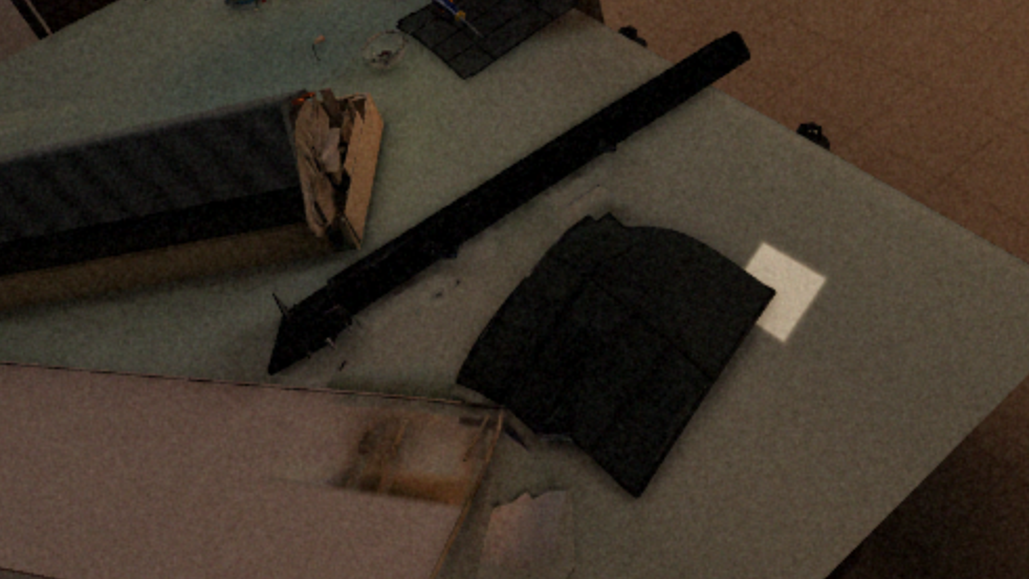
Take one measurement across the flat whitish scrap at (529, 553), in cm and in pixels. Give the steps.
True span ≈ 9.7 cm
Opposite edges: (484, 543), (573, 563)
Apparent span = √((573 − 484)² + (563 − 543)²) = 91 px
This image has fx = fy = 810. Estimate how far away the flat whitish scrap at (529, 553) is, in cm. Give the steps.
Distance = focal length × true span ÷ apparent span = 810 × 9.7 ÷ 91 = 86.3 cm
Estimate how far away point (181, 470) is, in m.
0.979
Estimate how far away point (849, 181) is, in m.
1.055
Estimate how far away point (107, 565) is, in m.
0.871
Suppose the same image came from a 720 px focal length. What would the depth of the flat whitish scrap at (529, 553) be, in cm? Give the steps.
Distance = focal length × true span ÷ apparent span = 720 × 9.7 ÷ 91 = 76.7 cm
